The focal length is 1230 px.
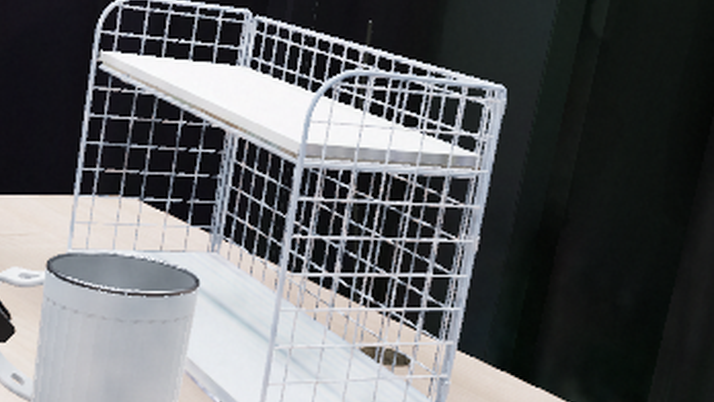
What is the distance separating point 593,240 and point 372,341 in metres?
1.562

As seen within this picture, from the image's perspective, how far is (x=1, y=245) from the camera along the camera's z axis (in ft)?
3.853

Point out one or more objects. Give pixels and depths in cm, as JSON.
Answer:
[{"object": "white mug", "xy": [89, 296], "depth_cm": 64.2}, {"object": "wire rack", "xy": [275, 374], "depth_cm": 90.7}]

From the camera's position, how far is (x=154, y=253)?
1.181m

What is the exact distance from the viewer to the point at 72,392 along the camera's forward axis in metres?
0.652

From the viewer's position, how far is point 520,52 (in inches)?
96.35

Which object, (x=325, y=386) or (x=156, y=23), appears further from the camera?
(x=156, y=23)

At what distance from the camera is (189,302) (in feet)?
2.199

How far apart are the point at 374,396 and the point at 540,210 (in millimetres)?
1687

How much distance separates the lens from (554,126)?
8.112 ft

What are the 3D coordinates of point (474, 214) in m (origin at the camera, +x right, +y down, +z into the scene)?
(0.084, 0.010, 0.877)

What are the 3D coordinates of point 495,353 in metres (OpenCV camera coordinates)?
(0.285, 0.314, 2.532)

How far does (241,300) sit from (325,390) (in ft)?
0.680

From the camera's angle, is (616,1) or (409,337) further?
(616,1)

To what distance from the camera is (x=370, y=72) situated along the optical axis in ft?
2.607

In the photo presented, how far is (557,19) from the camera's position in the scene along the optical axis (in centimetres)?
239.2

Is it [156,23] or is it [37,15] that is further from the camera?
[156,23]

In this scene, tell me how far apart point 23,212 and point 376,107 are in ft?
4.653
